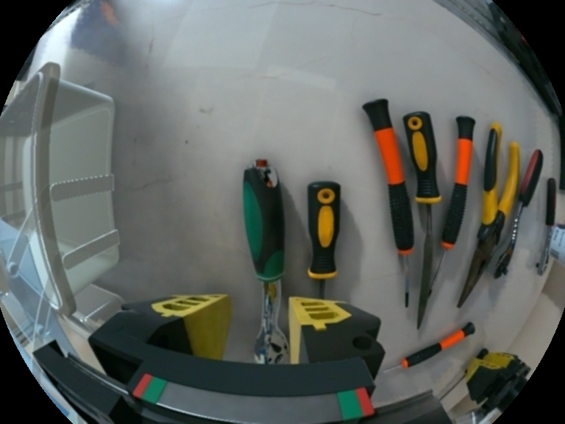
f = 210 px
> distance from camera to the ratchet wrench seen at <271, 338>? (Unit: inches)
Approximately 4.8 inches.
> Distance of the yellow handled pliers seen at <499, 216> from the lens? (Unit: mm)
Maybe 107 millimetres.
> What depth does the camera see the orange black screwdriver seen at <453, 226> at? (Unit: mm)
About 108 millimetres.
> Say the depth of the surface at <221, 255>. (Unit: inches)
The camera is 5.0 inches from the surface at <221, 255>.
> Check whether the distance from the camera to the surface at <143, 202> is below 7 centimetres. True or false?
False
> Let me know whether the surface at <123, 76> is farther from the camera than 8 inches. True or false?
False
